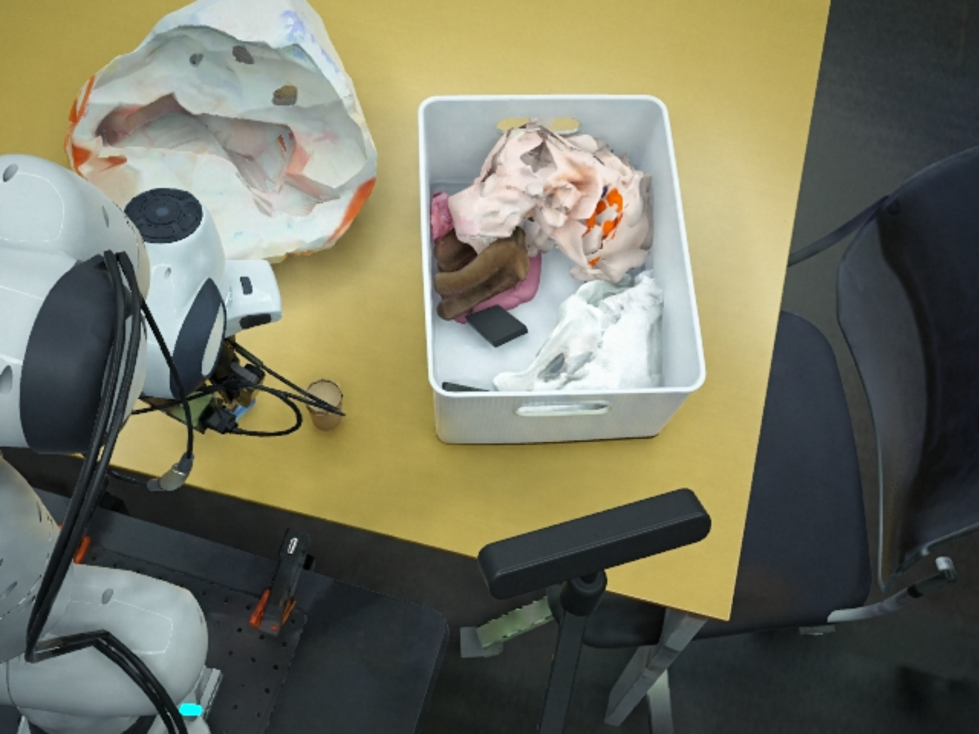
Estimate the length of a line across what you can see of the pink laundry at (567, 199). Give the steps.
Real span ≈ 21.2 cm
Endpoints: (480, 176), (653, 222)
Span in pixels = sqrt((653 - 480)^2 + (222 - 176)^2) = 179 px
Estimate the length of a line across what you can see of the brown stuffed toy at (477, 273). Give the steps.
Real span ≈ 10.5 cm
Endpoints: (436, 274), (527, 272)
Span in pixels = sqrt((527 - 436)^2 + (274 - 272)^2) = 91 px
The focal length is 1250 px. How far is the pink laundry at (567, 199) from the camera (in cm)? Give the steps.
Depth = focal length * real span / span in pixels = 1250 * 21.2 / 179 = 148.0 cm
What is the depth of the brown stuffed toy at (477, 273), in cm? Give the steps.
Depth = focal length * real span / span in pixels = 1250 * 10.5 / 91 = 144.2 cm
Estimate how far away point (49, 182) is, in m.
0.751
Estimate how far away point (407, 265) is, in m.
1.512
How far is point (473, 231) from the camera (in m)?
1.438
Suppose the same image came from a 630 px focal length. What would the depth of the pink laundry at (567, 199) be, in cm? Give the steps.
Depth = focal length * real span / span in pixels = 630 * 21.2 / 179 = 74.6 cm
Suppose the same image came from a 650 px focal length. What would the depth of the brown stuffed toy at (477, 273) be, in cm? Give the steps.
Depth = focal length * real span / span in pixels = 650 * 10.5 / 91 = 75.0 cm
